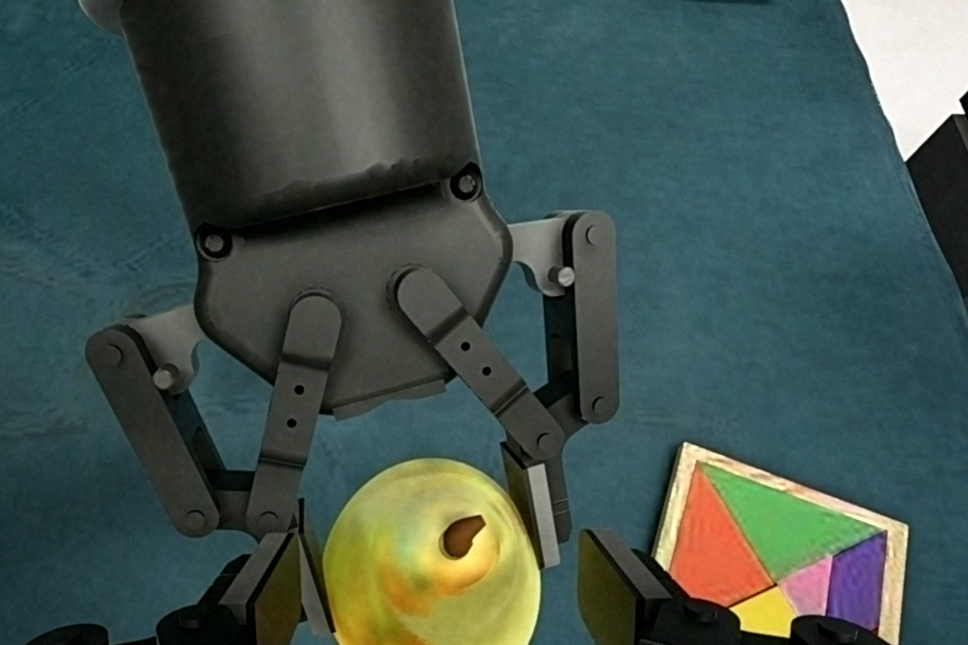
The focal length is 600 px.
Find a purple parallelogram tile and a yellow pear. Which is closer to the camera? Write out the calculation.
Purple parallelogram tile: at (855, 593), depth ≈ 30.3 cm
Yellow pear: at (444, 581), depth ≈ 12.6 cm
Depths: 12.6 < 30.3
Closer: yellow pear
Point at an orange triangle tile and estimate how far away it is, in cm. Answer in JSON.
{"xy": [729, 558], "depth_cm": 31.0}
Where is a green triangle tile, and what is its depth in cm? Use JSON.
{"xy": [771, 517], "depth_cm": 31.8}
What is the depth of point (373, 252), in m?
0.15
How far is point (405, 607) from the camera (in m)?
0.14
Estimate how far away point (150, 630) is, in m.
0.30
